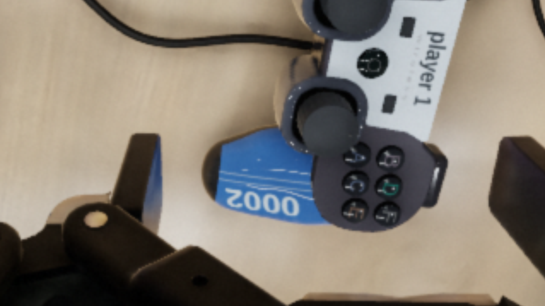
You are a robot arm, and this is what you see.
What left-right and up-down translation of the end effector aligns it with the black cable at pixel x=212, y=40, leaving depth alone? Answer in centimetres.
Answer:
Adjust 2.9cm left and 0.5cm up.
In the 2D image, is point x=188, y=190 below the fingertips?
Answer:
Yes.
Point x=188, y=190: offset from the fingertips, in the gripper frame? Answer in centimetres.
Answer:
Move the gripper 3.9cm left, 6.7cm down and 8.9cm forward.
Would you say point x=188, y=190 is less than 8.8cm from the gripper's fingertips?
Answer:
no
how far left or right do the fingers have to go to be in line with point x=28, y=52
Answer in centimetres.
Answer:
Approximately 10.4cm left.
